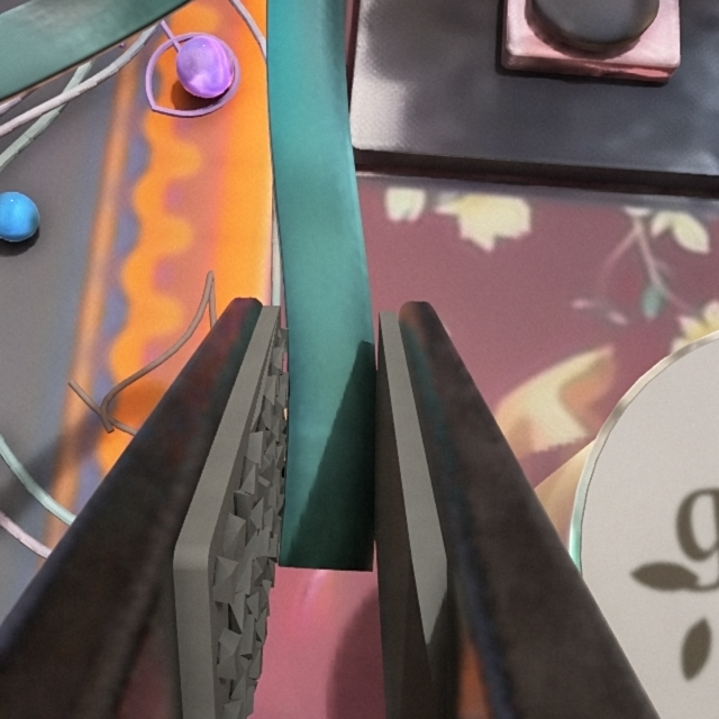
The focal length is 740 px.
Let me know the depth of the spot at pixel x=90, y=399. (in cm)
24.6 cm
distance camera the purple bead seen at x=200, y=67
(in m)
0.260 m
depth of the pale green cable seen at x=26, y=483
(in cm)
23.8 cm
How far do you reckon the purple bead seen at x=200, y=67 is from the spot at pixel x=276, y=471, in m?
0.219 m
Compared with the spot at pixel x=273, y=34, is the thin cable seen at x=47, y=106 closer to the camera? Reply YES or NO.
NO
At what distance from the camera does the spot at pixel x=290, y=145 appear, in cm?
9.7 cm
